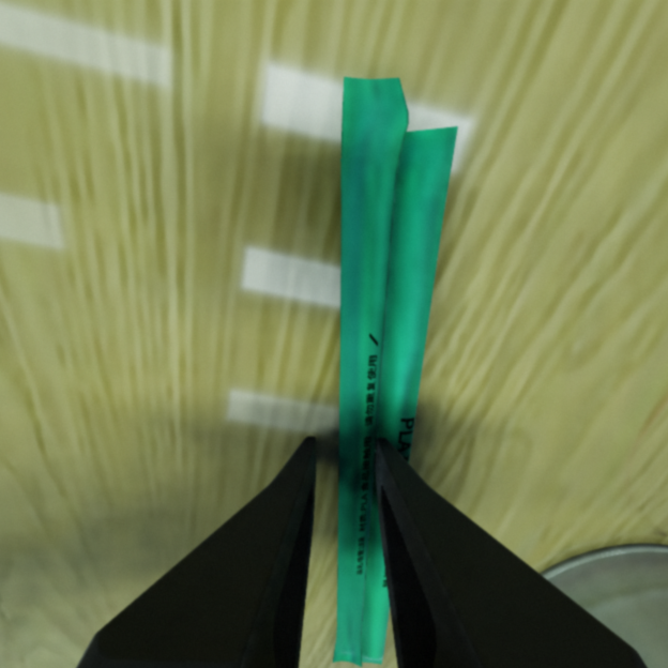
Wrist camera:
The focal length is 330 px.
> Checking: how far is pixel (453,394) from my camera right now (millimetres)? Number only.
107
> The green straw at pixel (367,248) is how far from the camera (millimetres)? Number only.
82
> Report the depth difference of pixel (563,474) with respect to pixel (208,636). [millimetres] Number only.
84
> Compared with pixel (376,5), is pixel (667,525) farther from the camera?
yes
> What's the distance from my viewpoint to pixel (54,319) (millimetres)? Number only.
93
